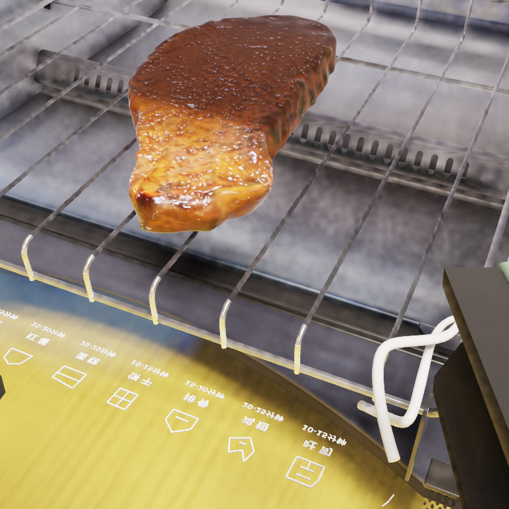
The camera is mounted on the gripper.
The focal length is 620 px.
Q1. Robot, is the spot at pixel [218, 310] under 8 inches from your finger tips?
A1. yes

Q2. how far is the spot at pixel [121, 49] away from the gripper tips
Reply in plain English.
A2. Something like 8.1 inches.

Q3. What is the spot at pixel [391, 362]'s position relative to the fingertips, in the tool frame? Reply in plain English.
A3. It's 1.5 inches to the right, 2.6 inches down and 3.1 inches forward.

